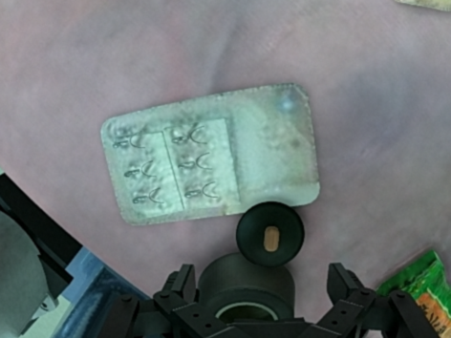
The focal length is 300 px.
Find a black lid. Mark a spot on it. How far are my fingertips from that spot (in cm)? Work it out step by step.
Where the fingertips would meet: at (261, 274), depth ≈ 19.1 cm
Black lid: at (268, 230), depth ≈ 24.3 cm
Ahead = object depth - fingertip depth = 24.3 - 19.1 = 5.2 cm
Right of the fingertips ≈ 0.9 cm
Down from the fingertips ≈ -2.2 cm
Distance = sqrt(ahead^2 + right^2 + down^2) = sqrt(5.2^2 + 0.9^2 + (-2.2)^2) = 5.7 cm
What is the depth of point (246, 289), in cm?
23.7
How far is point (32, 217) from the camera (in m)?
0.30
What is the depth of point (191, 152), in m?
0.24
